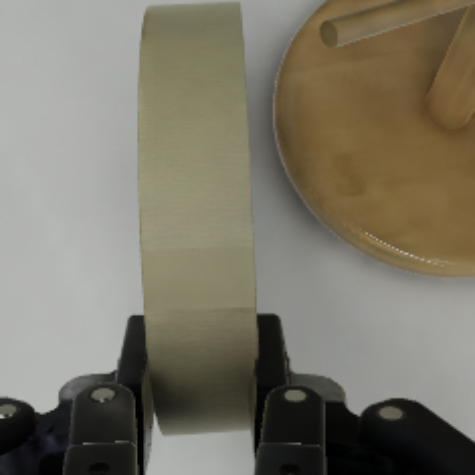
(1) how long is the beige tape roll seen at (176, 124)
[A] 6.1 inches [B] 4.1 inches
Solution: B
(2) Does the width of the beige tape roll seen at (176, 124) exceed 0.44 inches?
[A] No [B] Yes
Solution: B
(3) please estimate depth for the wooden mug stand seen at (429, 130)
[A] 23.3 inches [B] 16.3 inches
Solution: B
